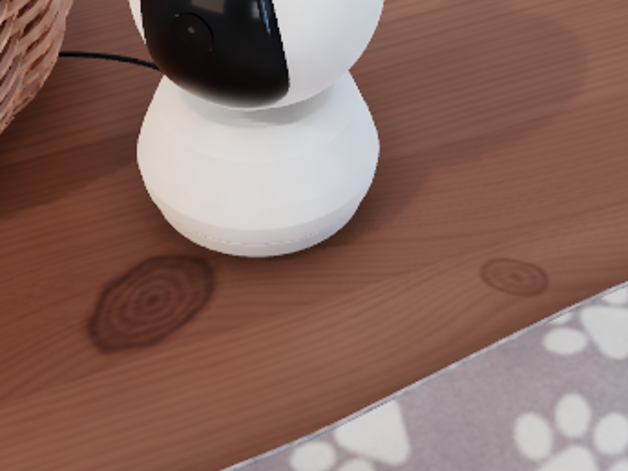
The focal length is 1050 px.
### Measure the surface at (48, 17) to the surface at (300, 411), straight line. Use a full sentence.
Taking depth into account, the surface at (48, 17) and the surface at (300, 411) are 138 millimetres apart.

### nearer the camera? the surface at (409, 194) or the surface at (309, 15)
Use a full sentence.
Of the surface at (409, 194) and the surface at (309, 15), the lower depth value goes to the surface at (309, 15).

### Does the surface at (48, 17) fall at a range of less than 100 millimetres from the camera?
No.

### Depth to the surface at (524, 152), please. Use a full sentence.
The camera is separated from the surface at (524, 152) by 342 millimetres.

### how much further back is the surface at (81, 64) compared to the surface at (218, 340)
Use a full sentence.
In this image, the surface at (81, 64) is behind the surface at (218, 340) by roughly 84 millimetres.

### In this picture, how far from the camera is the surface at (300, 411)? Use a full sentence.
In camera coordinates, the surface at (300, 411) has a depth of 273 millimetres.

